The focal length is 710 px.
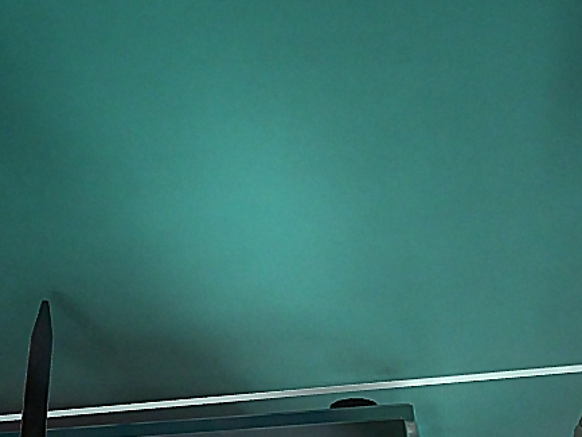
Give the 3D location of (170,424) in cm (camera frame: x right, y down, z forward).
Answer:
(-3.2, 5.5, 18.9)

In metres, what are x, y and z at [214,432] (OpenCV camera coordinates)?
(-0.020, 0.054, 0.181)

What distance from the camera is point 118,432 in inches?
7.49

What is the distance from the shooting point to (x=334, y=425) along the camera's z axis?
0.175 m

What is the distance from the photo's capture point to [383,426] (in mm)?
172

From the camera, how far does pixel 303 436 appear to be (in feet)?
0.574

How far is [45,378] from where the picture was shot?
0.139 m

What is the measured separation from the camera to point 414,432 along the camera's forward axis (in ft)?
0.597

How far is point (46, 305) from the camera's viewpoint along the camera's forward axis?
0.479ft

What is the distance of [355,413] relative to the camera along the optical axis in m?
0.180

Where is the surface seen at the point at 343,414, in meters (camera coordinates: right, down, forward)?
(0.013, 0.050, 0.180)

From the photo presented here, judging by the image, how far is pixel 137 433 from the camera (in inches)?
7.44
